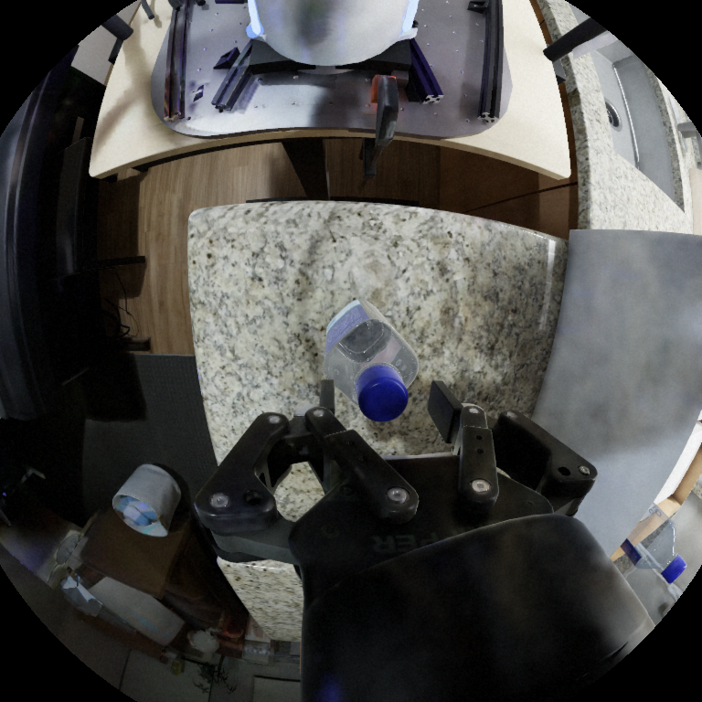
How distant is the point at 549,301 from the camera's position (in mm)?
335

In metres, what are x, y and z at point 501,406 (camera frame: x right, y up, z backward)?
(0.228, -0.084, -0.382)

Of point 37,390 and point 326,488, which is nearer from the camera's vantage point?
point 326,488

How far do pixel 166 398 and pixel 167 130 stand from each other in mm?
1475

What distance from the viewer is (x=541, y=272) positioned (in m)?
0.322

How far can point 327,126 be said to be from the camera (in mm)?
235

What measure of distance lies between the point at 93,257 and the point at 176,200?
54.6 cm

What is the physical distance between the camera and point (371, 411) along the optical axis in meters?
0.163

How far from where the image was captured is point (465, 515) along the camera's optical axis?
0.222 ft

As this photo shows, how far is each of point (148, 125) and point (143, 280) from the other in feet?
3.985

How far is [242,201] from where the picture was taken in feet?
3.499

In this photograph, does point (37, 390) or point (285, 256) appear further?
point (37, 390)

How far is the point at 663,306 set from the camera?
0.156 m

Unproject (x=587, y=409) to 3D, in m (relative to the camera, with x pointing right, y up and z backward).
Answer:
(0.299, -0.073, -0.266)

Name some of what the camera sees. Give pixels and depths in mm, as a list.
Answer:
- grey cylinder (150, 481): 1242 mm
- bottle (344, 362): 196 mm

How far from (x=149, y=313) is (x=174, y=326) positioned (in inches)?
6.67

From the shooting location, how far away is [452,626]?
2.3 centimetres

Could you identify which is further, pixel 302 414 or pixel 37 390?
pixel 37 390
